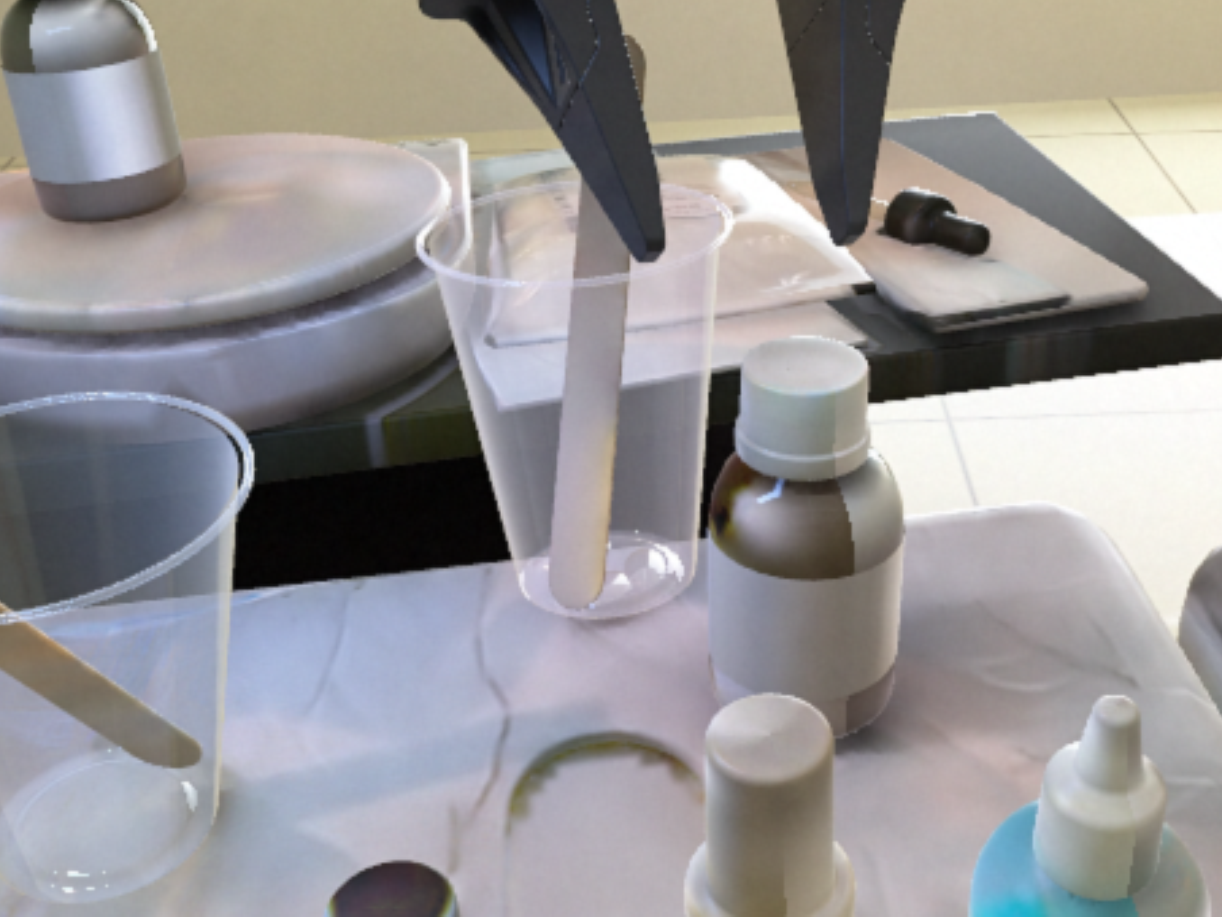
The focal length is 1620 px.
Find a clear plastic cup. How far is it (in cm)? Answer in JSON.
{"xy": [85, 761], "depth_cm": 29.0}
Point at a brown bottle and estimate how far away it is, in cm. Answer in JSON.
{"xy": [74, 106], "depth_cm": 44.7}
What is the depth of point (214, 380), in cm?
41.4
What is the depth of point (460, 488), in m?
0.553
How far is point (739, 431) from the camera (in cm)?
33.3
